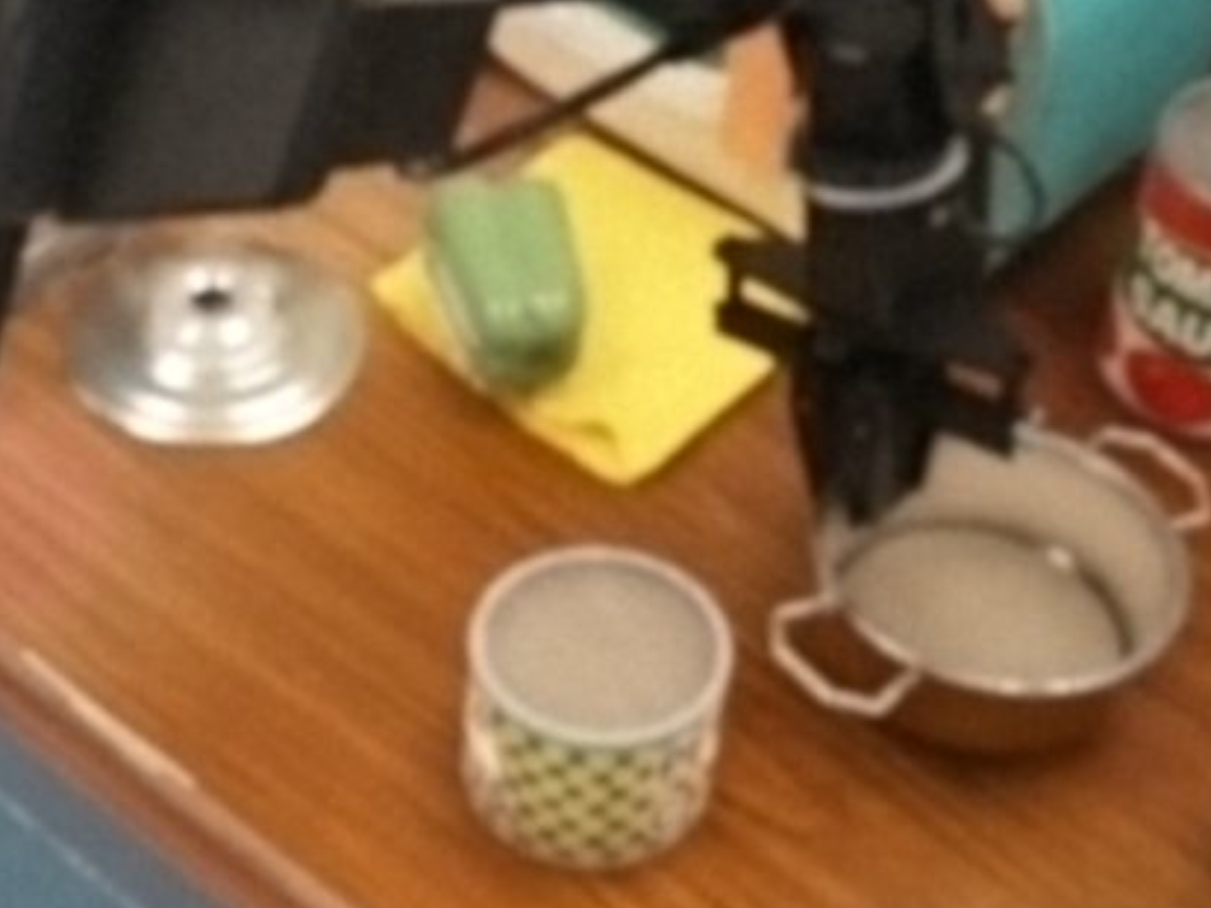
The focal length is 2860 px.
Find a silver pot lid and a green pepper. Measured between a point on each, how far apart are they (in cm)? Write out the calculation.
Silver pot lid: pixel (216, 327), depth ~ 84.2 cm
Green pepper: pixel (515, 310), depth ~ 81.5 cm
Difference across the image ~ 8.7 cm
Depth difference = 84.2 - 81.5 = 2.7 cm
Straight-line distance = sqrt(difference across the image**2 + depth difference**2) = sqrt(8.7**2 + 2.7**2) = 9.1 cm
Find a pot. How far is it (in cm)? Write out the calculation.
Pixel: (980, 642)
Edge pixels: (814, 508), (1172, 635)
Size in pixels = sqrt((1172 - 814)**2 + (635 - 508)**2) = 380 px
Physical size ~ 9.8 cm
Depth = focal length * physical size / size in pixels = 2860 * 9.8 / 380 = 73.8 cm
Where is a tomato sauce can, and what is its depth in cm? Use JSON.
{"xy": [1183, 345], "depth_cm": 82.1}
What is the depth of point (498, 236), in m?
0.83
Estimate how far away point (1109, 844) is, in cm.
74.5
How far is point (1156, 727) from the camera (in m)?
0.77
